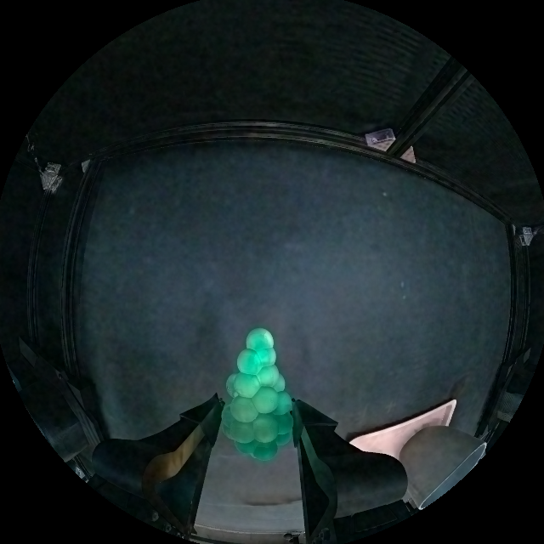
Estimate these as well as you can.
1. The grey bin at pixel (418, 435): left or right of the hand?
Confirmed: right.
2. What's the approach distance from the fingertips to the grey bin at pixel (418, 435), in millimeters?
67 mm in the pointing direction.
